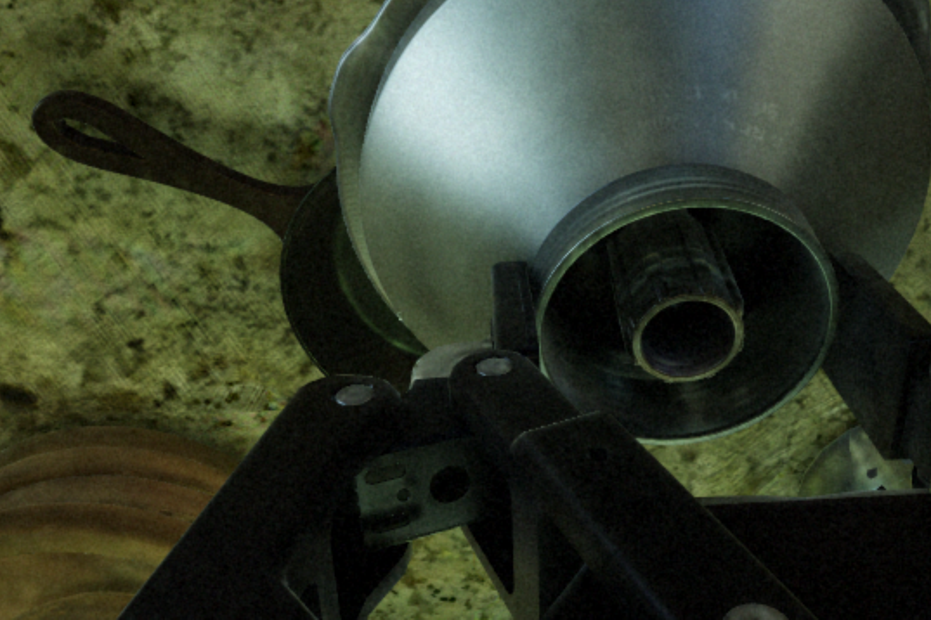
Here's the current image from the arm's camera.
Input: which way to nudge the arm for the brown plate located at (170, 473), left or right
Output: left
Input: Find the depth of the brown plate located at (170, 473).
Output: Roughly 427 millimetres from the viewpoint.
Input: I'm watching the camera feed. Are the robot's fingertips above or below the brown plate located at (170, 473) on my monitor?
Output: In the image, the robot's fingertips are above the brown plate located at (170, 473).
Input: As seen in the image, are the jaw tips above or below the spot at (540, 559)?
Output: In the image, the jaw tips are above the spot at (540, 559).
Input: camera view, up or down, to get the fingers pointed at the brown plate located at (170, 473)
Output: The answer is down.
